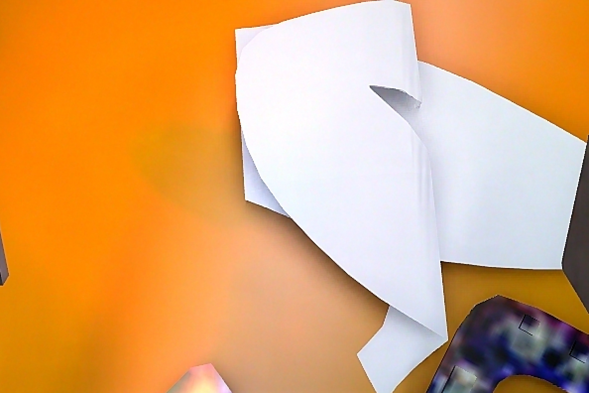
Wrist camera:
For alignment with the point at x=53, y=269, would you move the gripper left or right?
Left.
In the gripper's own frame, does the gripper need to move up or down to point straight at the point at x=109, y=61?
Down.
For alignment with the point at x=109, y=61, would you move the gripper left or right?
Left.
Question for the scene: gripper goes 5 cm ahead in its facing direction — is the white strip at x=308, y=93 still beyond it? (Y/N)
Y.
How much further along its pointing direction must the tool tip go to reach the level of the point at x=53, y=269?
2.9 in.
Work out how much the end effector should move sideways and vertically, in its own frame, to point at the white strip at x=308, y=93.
0.2 in right, 0.8 in down.
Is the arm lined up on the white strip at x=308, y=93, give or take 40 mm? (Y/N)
Y.
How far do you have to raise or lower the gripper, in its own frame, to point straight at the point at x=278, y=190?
1.5 in down.
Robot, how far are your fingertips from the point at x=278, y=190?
3.3 in.
